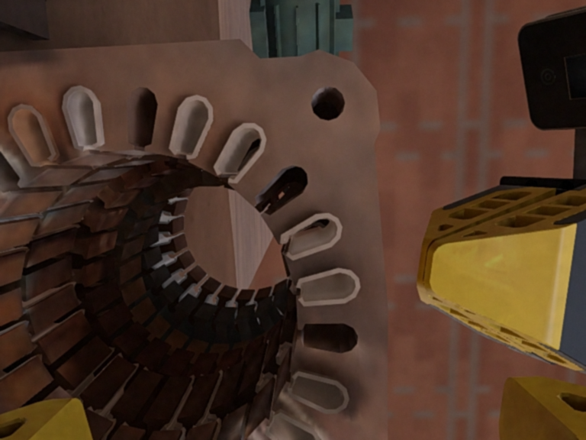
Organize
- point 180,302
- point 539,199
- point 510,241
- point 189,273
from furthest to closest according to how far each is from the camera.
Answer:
1. point 189,273
2. point 180,302
3. point 539,199
4. point 510,241

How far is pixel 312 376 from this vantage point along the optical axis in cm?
12.2

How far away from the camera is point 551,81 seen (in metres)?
0.213

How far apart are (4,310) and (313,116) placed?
0.090 meters

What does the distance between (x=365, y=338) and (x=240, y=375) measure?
66 mm

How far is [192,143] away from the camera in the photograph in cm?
13.4

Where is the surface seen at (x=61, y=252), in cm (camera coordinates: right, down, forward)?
(-7.2, 1.0, 17.9)

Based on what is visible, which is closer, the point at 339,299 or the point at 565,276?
the point at 339,299

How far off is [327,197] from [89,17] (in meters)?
0.184

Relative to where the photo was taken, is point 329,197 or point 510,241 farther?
point 510,241

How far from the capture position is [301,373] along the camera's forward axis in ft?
0.401

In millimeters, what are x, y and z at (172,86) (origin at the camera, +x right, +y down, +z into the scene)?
(-25, -28, 121)

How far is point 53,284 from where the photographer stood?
17.4 centimetres

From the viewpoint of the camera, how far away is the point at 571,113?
21.1cm

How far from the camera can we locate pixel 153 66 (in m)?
0.121

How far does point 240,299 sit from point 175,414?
12.7cm

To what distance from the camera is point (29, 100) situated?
4.81 inches
